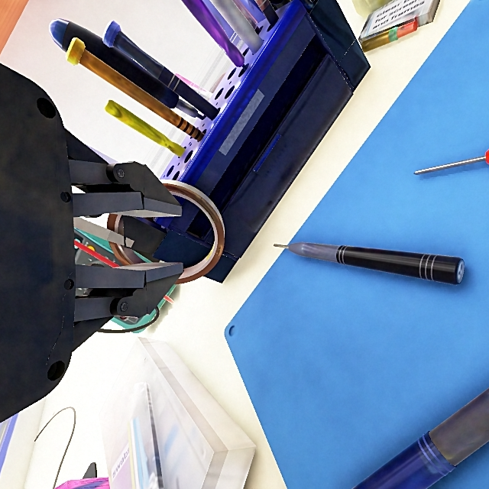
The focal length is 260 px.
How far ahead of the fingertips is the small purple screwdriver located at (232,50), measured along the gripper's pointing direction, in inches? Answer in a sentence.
Ignoring sideways offset, the small purple screwdriver located at (232,50) is ahead of the fingertips along the gripper's axis by 1.3 in.

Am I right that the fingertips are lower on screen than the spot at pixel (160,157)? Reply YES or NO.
YES.

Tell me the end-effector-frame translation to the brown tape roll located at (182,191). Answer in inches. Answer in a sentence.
The TCP reaches the brown tape roll located at (182,191) after a tool-frame translation of 0.1 in to the left, 1.4 in up and 1.2 in forward.

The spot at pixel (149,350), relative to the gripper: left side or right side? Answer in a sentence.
To line up with the spot at pixel (149,350), the gripper must shift left.

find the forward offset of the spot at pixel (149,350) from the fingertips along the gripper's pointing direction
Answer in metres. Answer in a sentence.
Ignoring sideways offset, the spot at pixel (149,350) is ahead of the fingertips along the gripper's axis by 0.073 m.

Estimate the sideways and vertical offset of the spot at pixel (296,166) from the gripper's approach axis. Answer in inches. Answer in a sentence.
Aligning the claw with the spot at pixel (296,166) in the gripper frame takes 3.1 in to the right and 2.7 in up.

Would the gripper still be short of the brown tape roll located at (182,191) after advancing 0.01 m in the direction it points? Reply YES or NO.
YES

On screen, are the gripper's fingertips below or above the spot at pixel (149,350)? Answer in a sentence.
The gripper's fingertips appear above the spot at pixel (149,350) in the 2D image.

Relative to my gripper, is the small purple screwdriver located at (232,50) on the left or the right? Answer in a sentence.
The small purple screwdriver located at (232,50) lies to the gripper's right.

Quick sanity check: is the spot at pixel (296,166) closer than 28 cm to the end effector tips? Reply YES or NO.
YES

